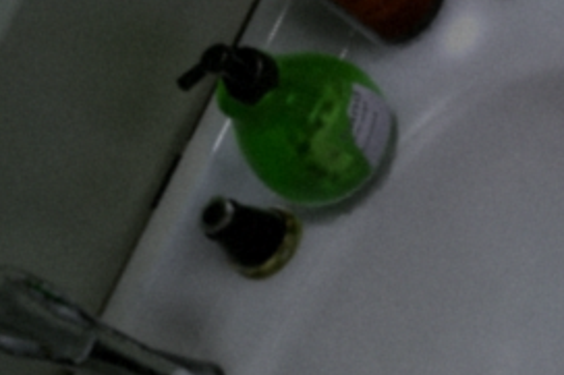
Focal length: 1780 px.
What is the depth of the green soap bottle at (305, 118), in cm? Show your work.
True size ≈ 13.2 cm
Endpoints: (234, 47), (366, 179)
Size in the image = sqrt((366 - 234)^2 + (179 - 47)^2) = 187 px
Depth = focal length * true size / size in the image = 1780 * 13.2 / 187 = 125.6 cm
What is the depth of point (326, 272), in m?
1.253
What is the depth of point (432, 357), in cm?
128.0
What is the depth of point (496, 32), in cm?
125.2
